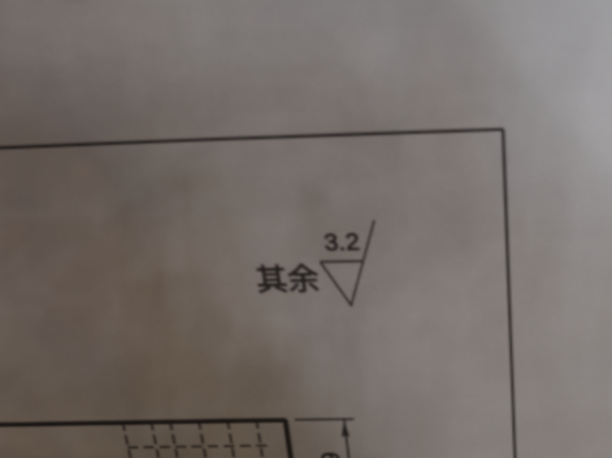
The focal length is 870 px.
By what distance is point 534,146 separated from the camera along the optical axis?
73 mm

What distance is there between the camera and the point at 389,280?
81mm

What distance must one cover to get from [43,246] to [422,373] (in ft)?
0.125

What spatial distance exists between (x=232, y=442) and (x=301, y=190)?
2.9 centimetres

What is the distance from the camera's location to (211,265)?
0.279 feet

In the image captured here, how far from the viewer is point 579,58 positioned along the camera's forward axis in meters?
0.070

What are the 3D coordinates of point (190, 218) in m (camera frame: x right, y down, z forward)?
(-0.010, -0.001, 0.084)

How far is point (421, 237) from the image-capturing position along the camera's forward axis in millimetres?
79

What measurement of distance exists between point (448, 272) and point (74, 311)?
37mm

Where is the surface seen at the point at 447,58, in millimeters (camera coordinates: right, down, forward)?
(12, -14, 73)

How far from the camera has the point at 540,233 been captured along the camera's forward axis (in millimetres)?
76

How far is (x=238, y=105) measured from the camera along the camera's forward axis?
7.9 cm

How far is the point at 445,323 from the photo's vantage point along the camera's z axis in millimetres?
81

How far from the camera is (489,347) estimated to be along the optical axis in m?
0.081

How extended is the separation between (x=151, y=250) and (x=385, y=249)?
0.88 inches

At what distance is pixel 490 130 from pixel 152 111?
0.099 feet

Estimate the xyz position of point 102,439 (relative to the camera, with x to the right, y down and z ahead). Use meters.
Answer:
(-0.021, 0.022, 0.094)
